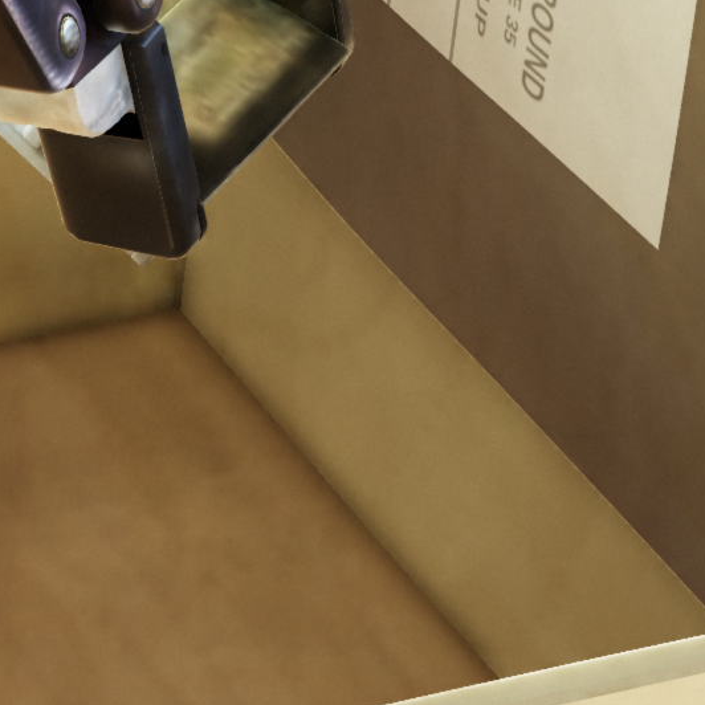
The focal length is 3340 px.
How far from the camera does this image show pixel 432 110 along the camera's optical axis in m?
0.678

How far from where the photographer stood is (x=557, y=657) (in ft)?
2.260

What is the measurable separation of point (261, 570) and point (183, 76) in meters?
0.273

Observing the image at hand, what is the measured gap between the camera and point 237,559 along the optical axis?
741 millimetres

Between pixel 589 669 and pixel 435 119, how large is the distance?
15.40 inches

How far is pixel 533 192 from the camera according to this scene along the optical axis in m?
0.645

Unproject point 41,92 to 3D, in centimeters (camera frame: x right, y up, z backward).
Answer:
(-3.9, 3.3, -42.2)

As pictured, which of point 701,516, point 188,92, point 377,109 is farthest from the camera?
point 377,109

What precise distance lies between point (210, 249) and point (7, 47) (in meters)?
0.394

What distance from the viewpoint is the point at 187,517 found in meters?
0.753

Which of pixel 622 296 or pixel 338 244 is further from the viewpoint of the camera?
pixel 338 244

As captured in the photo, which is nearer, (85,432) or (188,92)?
(188,92)

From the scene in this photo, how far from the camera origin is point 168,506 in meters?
0.756

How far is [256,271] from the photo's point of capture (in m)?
0.787

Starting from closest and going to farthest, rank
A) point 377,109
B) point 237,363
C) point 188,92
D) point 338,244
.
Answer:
point 188,92
point 377,109
point 338,244
point 237,363

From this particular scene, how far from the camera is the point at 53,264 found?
2.639 ft

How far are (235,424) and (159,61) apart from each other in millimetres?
342

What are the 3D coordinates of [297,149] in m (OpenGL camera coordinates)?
(-0.012, 0.045, -0.738)

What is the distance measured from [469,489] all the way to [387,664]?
0.136ft

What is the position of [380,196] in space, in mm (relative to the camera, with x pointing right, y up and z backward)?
(6, 33, -703)

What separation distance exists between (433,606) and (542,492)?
62mm

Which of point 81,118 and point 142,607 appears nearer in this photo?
point 81,118

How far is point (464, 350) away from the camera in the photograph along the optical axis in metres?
0.701
